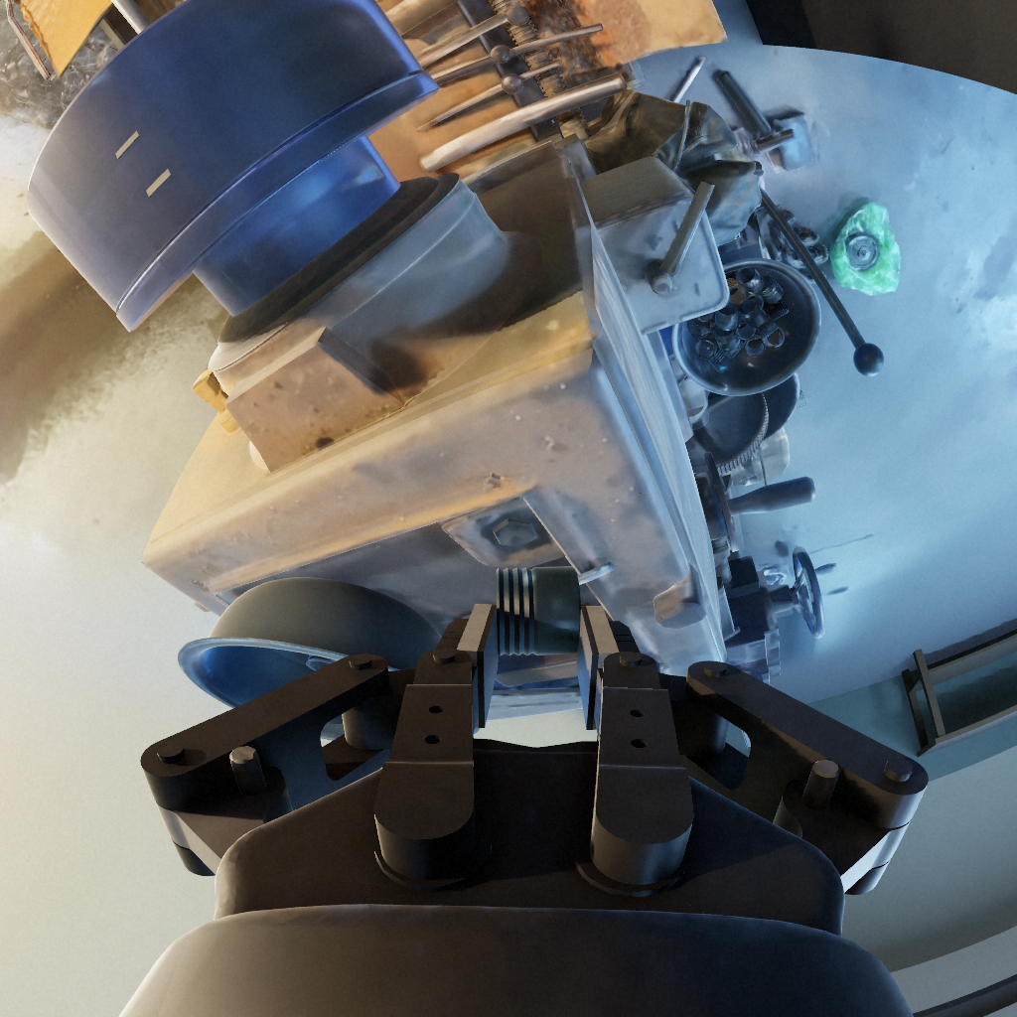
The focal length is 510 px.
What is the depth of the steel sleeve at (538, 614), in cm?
16.2
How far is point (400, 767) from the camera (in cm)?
6.1
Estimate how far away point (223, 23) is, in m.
0.101
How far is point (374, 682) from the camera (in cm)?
10.1
